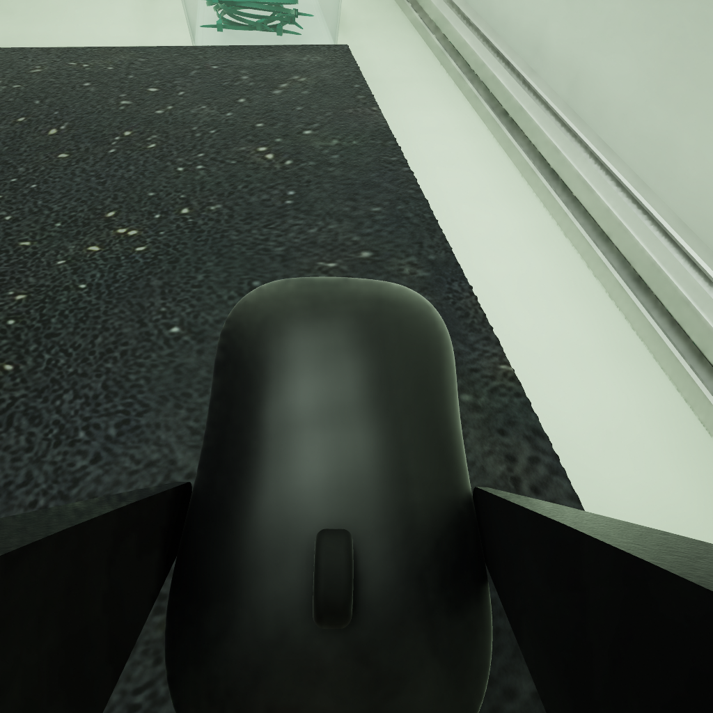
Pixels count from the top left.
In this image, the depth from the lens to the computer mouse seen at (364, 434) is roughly 10 cm.
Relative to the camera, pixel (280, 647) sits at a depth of 9 cm.
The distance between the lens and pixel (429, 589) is 9 cm.
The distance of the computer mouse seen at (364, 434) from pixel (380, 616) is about 3 cm.
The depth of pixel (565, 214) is 34 cm.
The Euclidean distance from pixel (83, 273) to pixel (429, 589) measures 26 cm.
